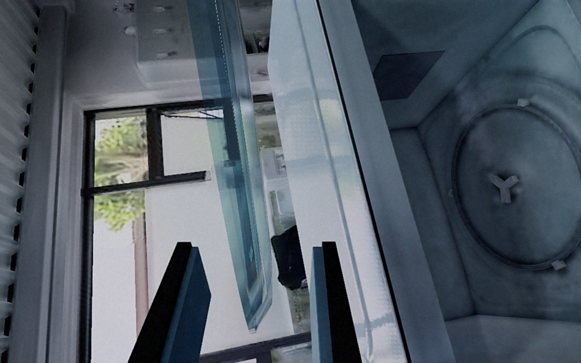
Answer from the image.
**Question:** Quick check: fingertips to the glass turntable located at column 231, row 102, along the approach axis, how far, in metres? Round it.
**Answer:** 0.01

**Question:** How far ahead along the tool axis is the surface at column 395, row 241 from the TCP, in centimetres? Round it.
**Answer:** 6

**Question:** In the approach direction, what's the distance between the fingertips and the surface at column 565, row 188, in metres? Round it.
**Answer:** 0.17

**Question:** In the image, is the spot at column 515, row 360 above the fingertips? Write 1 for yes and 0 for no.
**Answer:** 0

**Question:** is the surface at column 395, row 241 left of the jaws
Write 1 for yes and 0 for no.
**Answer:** 0

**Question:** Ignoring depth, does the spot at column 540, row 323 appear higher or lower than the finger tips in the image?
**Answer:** lower

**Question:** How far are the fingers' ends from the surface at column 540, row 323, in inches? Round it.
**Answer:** 14

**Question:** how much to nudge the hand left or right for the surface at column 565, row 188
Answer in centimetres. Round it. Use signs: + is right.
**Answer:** 27

